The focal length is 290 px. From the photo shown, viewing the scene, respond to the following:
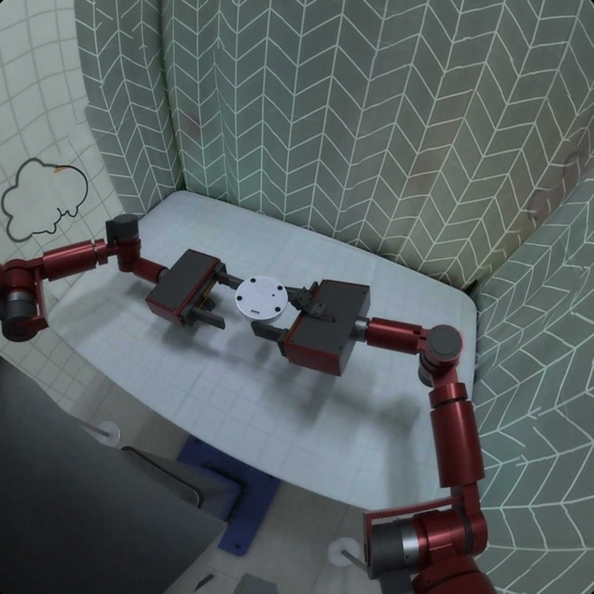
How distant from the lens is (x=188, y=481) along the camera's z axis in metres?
0.375

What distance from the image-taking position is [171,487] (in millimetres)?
297

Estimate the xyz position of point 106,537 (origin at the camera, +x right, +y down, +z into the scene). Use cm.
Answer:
(-7.1, 9.0, 6.4)

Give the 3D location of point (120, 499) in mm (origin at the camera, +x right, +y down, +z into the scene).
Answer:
(-101, 115, 114)

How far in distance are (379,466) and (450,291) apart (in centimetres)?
50.3

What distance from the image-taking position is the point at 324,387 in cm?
52.9

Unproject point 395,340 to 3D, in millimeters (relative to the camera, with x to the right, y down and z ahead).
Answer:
(134, 59, 372)

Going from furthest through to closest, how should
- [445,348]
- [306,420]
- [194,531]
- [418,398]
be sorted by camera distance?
1. [418,398]
2. [306,420]
3. [445,348]
4. [194,531]

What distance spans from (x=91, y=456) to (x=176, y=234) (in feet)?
2.226

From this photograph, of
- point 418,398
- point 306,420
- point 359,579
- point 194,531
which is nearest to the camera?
point 194,531

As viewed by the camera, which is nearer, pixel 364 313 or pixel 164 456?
pixel 364 313

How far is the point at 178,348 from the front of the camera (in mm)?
544

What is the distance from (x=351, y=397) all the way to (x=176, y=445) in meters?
0.920

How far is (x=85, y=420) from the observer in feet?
3.339

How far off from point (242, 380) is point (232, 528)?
2.695ft

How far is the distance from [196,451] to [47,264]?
93.3 centimetres

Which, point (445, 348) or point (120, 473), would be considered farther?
point (445, 348)

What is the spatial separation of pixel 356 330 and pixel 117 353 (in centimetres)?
48.0

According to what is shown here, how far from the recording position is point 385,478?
1.406ft

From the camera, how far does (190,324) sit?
0.496 metres

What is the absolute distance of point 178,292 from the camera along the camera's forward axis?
498 millimetres

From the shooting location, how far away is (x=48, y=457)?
0.093m
